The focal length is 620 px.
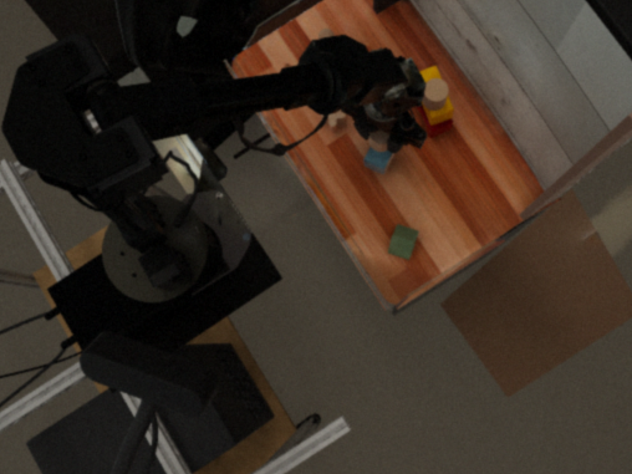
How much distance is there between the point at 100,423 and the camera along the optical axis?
2.791 ft

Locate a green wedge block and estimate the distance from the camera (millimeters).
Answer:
(406, 235), 766 millimeters

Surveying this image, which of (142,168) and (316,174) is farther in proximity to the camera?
(316,174)

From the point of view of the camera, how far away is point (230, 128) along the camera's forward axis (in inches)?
54.06

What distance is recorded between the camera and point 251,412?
0.986 metres

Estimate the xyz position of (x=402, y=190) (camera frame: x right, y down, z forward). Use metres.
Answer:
(0.111, -0.059, 0.790)

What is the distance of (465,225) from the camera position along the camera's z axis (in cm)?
77.4

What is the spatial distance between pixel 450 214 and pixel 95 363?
1.639 ft

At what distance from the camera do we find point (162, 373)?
0.395 meters

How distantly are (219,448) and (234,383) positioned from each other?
17.5 cm

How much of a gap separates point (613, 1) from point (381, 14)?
1.457 feet

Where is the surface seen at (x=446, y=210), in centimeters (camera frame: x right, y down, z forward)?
(16.5, -3.3, 78.0)

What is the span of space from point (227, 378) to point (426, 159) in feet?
1.524

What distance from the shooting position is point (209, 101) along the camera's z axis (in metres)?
0.443

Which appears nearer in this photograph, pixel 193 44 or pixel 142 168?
pixel 142 168

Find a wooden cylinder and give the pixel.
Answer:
(434,100)

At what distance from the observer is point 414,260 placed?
77.4 cm

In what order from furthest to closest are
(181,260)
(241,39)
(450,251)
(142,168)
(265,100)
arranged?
(241,39), (450,251), (181,260), (265,100), (142,168)

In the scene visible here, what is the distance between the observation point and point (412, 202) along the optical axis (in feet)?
2.579
